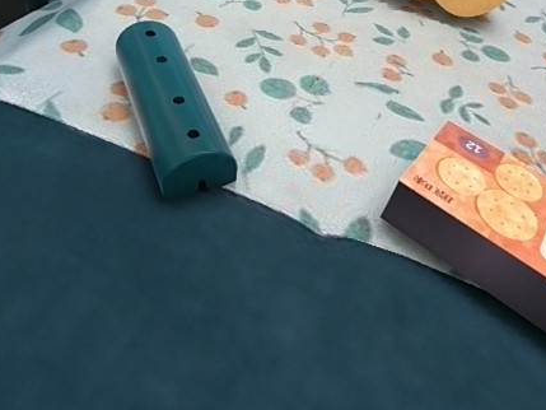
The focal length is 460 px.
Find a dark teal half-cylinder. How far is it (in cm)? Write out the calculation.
Location: (168, 84)
Edges: (136, 119), (204, 95)
Apparent size = sqrt((204 - 136)^2 + (119 - 95)^2) = 72 px
Physical size: about 5.8 cm
Distance = focal length * physical size / apparent size = 460 * 5.8 / 72 = 37.1 cm
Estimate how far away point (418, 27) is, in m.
0.583
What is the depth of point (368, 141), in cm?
42.9
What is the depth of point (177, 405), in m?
0.261
